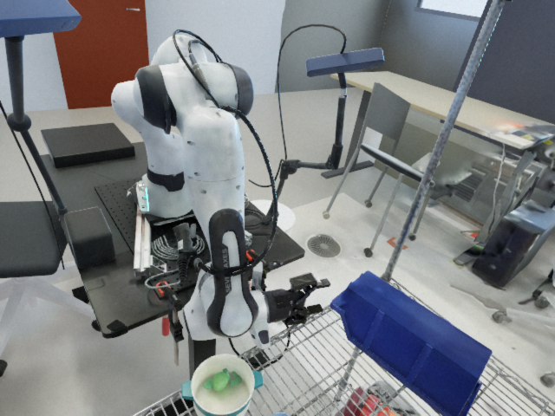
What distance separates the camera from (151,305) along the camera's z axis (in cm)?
85.7

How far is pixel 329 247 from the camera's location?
2355 millimetres

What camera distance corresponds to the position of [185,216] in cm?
109.2

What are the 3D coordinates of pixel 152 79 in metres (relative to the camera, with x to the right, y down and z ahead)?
(-0.207, -0.212, 0.574)

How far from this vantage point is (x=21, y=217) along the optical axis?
4.845ft

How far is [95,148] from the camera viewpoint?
1.41 m

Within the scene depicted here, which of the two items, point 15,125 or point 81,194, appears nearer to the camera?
point 15,125

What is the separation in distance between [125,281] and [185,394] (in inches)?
14.53

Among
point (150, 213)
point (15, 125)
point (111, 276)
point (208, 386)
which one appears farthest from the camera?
point (150, 213)

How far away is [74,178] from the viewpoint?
1.30 meters

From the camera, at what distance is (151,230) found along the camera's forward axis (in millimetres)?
1081

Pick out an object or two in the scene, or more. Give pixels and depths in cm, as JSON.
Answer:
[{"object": "flat black box", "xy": [107, 136], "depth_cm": 152.1}, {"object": "black cable attachment", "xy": [186, 247], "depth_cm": 95.4}, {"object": "green toy", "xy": [220, 382], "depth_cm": 71.5}, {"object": "dark box", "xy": [94, 235], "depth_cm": 90.4}, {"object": "blue plastic bin", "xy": [447, 367], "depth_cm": 72.2}]

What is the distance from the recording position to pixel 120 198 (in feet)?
3.96

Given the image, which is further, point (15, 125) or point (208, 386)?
point (15, 125)

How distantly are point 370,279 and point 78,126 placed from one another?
1431 millimetres

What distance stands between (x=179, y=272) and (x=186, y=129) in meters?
0.44

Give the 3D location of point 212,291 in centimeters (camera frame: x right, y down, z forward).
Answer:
(-12.7, 16.2, 67.4)

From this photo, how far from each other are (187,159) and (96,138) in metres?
1.12
